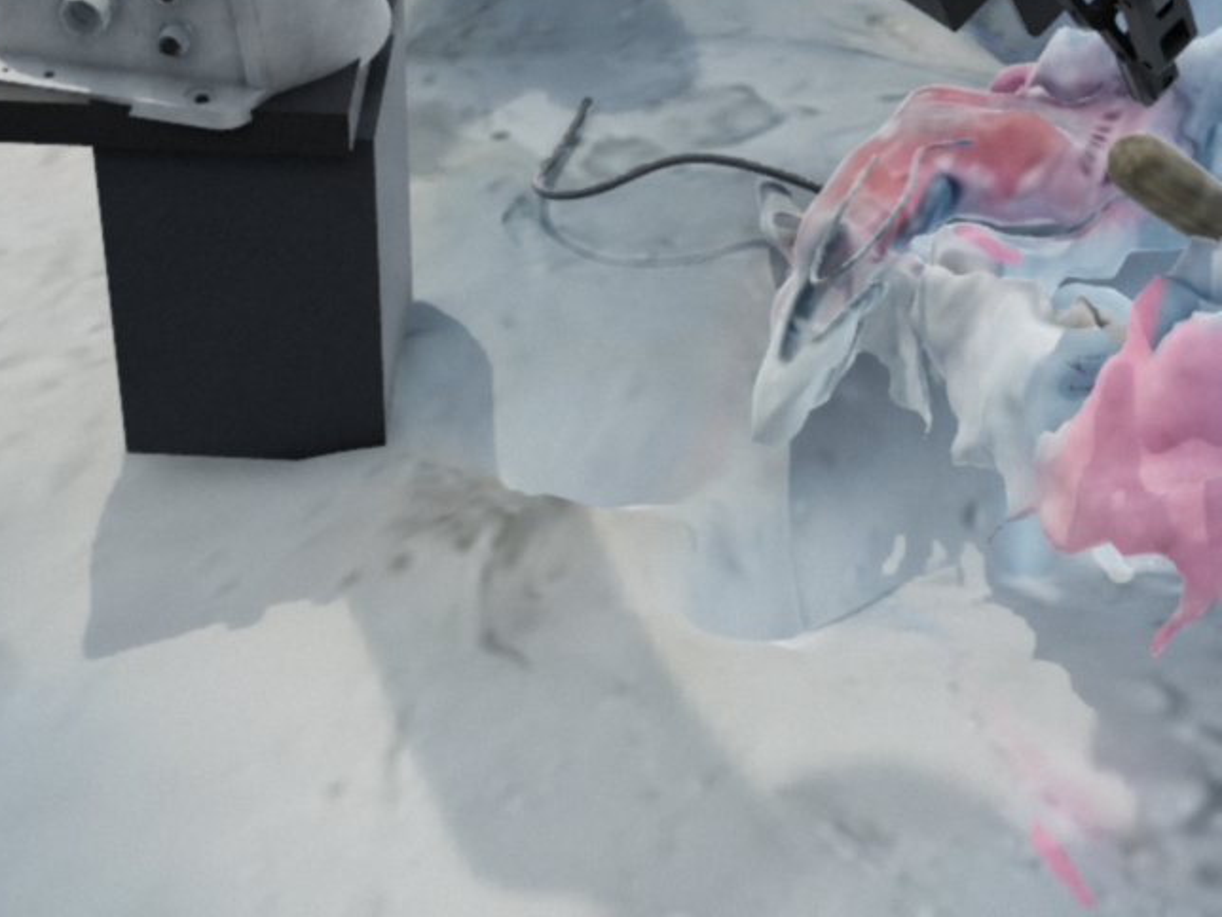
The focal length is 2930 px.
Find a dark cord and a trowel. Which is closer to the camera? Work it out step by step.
Dark cord: pixel (547, 166), depth ≈ 171.8 cm
Trowel: pixel (1156, 162), depth ≈ 134.6 cm
Compare the depths: 134.6 < 171.8
Answer: trowel
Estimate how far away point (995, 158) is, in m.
1.596
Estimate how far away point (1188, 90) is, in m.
1.578
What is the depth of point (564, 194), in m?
1.656
